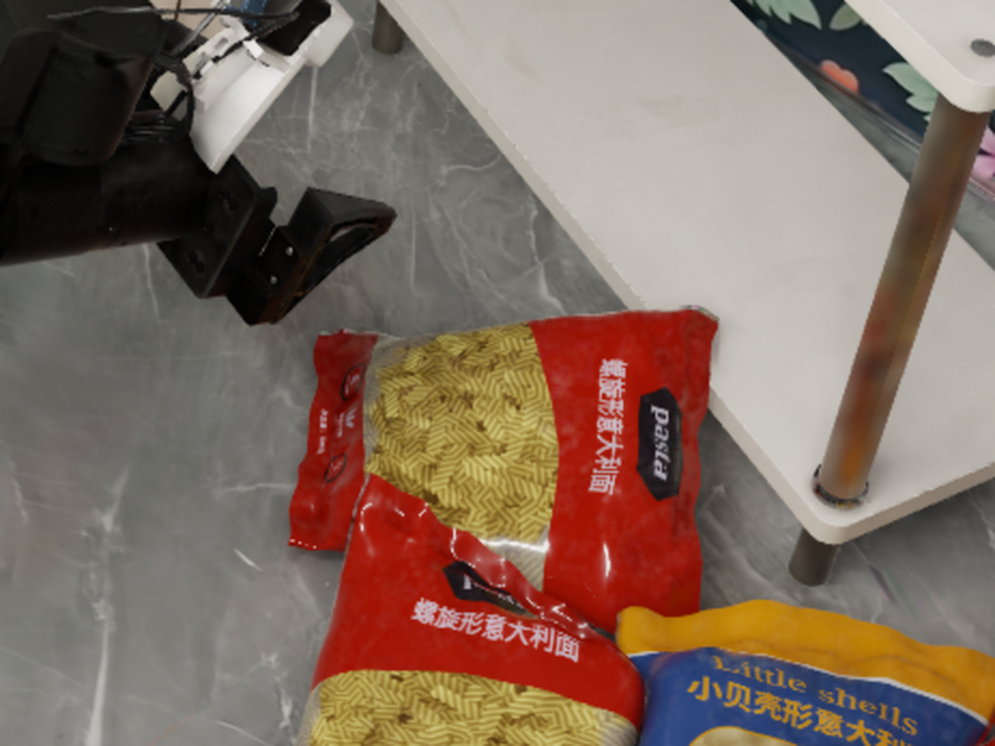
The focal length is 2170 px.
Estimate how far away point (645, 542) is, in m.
1.061
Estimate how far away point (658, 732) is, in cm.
98.4
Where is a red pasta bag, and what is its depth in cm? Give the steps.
Location: (557, 452)
Edge pixels: (307, 446), (700, 472)
Apparent size = √((700 - 307)² + (472 - 446)²) = 394 px
True size ≈ 20.9 cm
Depth = focal length × true size / apparent size = 2170 × 20.9 / 394 = 115.1 cm
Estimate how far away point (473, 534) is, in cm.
107.5
